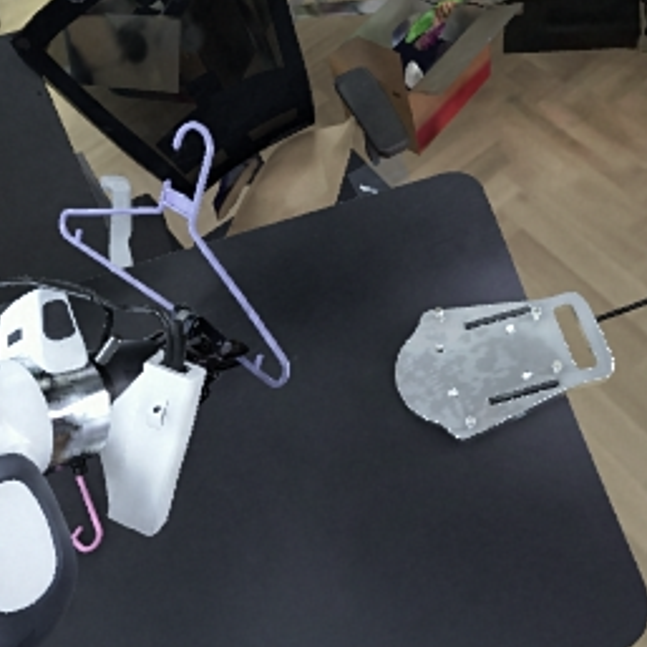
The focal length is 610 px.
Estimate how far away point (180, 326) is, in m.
0.410
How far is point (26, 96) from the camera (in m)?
1.187
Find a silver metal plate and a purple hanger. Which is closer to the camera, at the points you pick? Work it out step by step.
Silver metal plate: at (540, 343), depth: about 82.5 cm
Purple hanger: at (180, 207), depth: about 63.7 cm
Comparison: 63.7 < 82.5
Answer: purple hanger
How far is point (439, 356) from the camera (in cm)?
84.7
